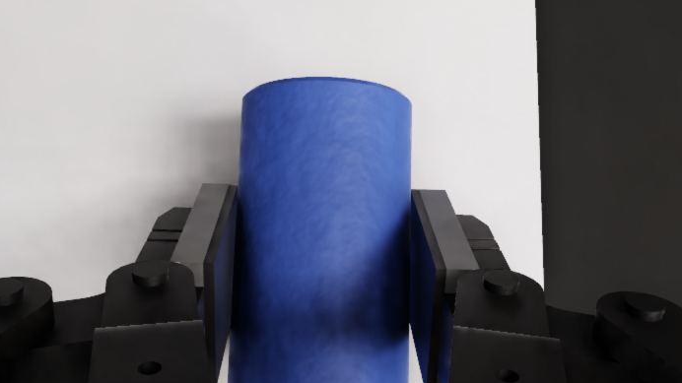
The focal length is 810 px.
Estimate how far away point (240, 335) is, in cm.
14.0
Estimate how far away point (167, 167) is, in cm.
18.1
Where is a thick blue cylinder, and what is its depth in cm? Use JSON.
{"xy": [355, 351], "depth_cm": 13.3}
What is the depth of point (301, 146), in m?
0.139
